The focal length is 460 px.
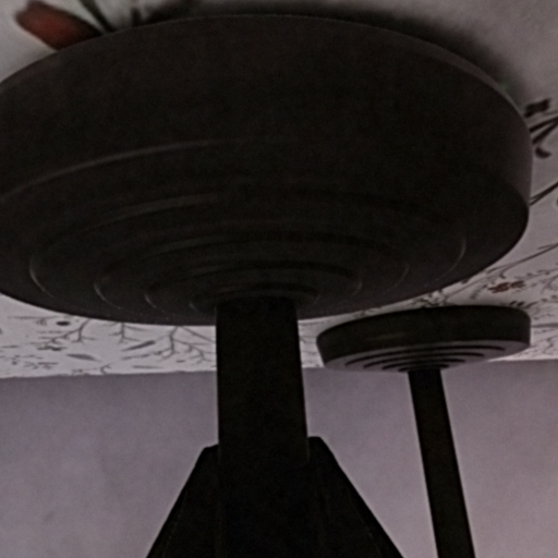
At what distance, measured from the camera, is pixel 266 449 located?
8.3 cm

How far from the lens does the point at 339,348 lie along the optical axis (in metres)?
0.234

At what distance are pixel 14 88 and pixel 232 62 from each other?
2.8 cm

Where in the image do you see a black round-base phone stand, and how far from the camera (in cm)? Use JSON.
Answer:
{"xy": [118, 194], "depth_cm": 5.8}

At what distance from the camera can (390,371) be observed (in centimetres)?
26.3

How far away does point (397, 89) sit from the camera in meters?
0.052

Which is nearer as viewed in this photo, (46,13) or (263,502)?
(46,13)

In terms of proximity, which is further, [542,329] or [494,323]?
[542,329]

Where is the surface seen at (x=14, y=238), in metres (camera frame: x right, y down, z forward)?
(-0.040, -0.007, 0.069)

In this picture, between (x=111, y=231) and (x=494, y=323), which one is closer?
(x=111, y=231)

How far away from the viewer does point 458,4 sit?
0.056m

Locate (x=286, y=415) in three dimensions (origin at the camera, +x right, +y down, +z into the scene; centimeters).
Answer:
(0.1, 2.4, 8.6)

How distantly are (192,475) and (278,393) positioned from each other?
21 mm

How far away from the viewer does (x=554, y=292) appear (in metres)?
0.201

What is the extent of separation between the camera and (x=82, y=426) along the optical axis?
0.413m

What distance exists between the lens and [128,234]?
0.067 meters

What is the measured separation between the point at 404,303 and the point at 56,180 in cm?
17.3
